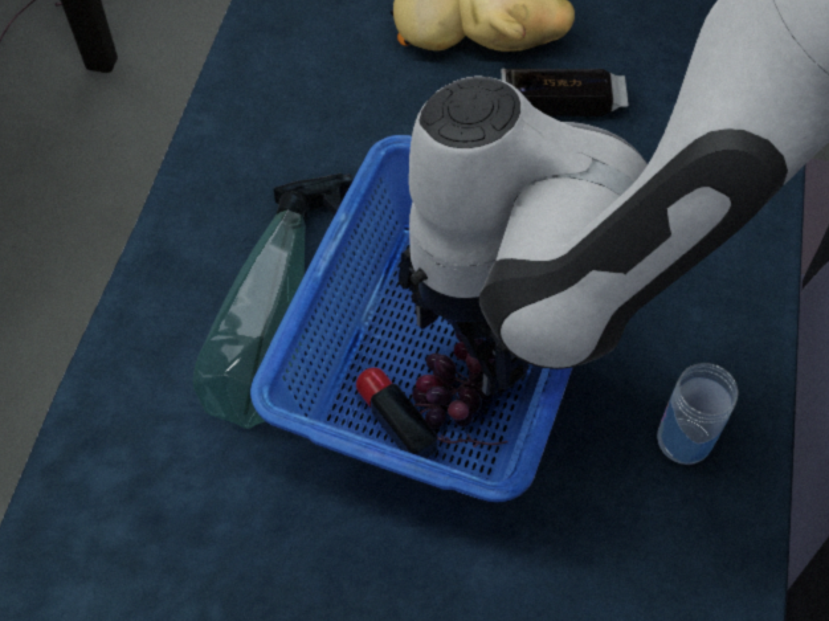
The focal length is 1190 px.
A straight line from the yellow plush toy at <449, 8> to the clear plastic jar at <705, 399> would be 53.7cm long.
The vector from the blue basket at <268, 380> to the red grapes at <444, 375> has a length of 17.8cm.
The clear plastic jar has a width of 5.4cm.
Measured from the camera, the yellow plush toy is 134.1cm away.
